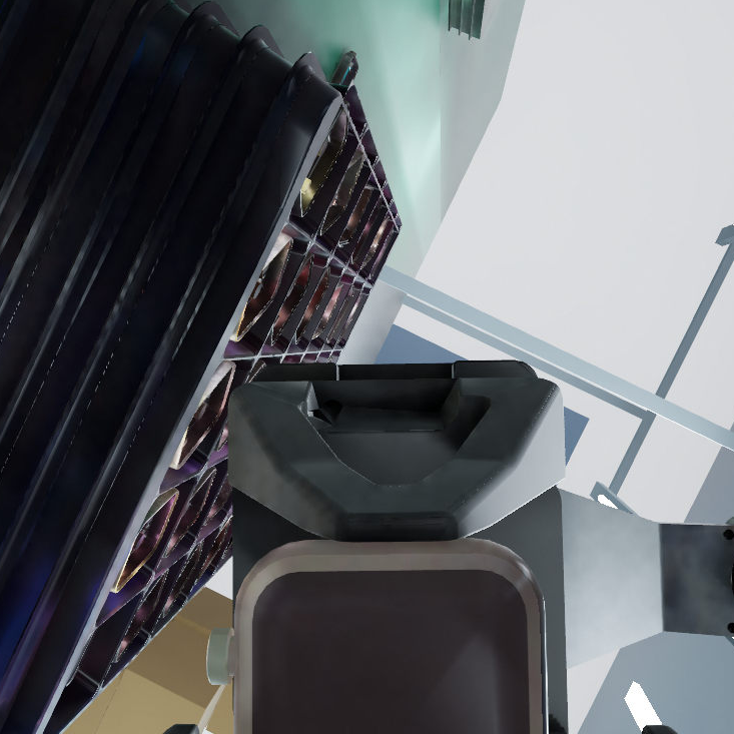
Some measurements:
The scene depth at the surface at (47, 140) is 12.6 inches.
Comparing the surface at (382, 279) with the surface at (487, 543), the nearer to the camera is the surface at (487, 543).
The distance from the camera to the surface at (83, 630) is 13.0 inches.
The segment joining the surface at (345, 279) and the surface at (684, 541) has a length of 16.8 inches.
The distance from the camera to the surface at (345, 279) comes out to 23.9 inches.
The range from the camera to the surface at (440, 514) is 4.2 inches.
